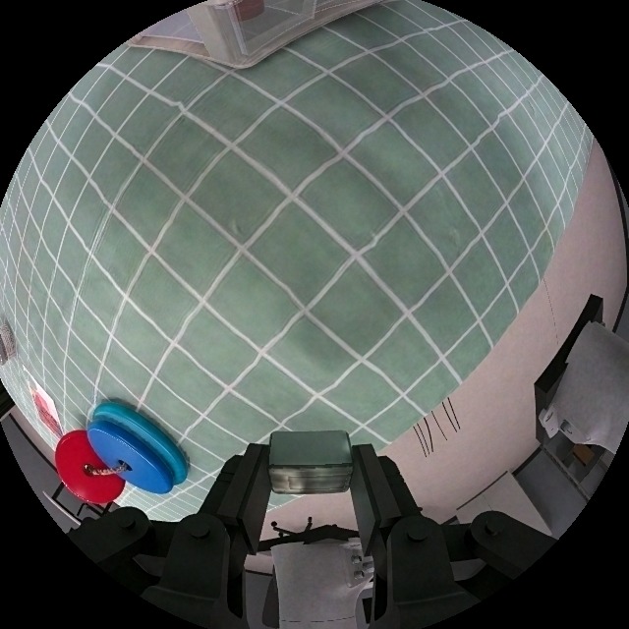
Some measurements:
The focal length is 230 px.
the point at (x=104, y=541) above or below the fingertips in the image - Below
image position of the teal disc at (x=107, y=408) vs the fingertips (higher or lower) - Higher
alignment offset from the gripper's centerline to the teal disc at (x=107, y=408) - Left: 182 millimetres and down: 30 millimetres
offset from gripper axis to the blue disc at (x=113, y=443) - Left: 179 millimetres and down: 62 millimetres
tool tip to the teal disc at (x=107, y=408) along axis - 62 millimetres
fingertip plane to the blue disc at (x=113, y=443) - 53 millimetres
